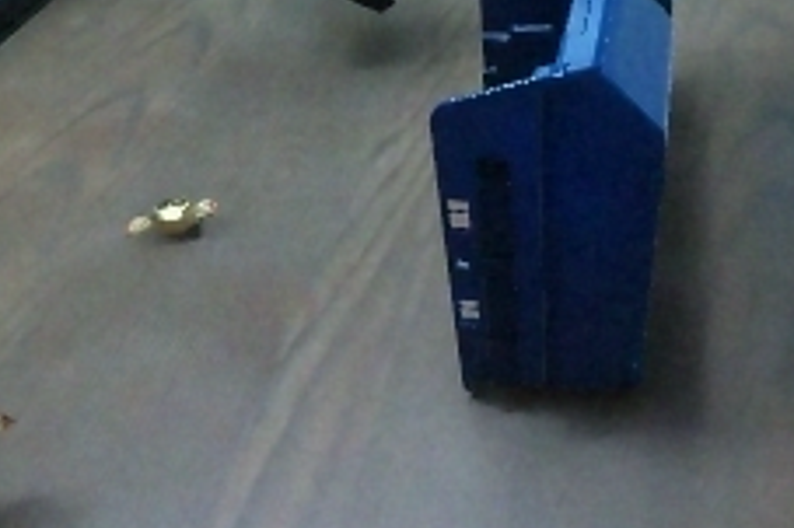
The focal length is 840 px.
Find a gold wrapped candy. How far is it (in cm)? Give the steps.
Location: (166, 215)
Edge pixels: (126, 225), (219, 206)
Apparent size = √((219 − 126)² + (225 − 206)²) = 95 px
Physical size ≈ 5.9 cm
Depth = focal length × physical size / apparent size = 840 × 5.9 / 95 = 52.2 cm
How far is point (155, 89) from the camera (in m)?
0.639
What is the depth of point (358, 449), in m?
0.380
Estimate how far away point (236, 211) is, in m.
0.517
